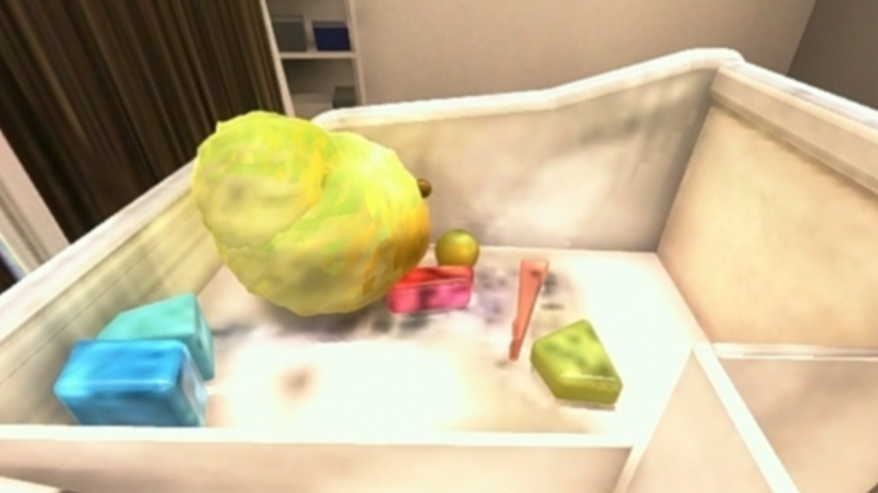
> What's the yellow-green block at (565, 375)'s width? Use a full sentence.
The real-world width of the yellow-green block at (565, 375) is close to 15mm.
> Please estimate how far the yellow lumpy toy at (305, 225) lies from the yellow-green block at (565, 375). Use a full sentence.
The Euclidean distance from the yellow lumpy toy at (305, 225) to the yellow-green block at (565, 375) measures 62mm.
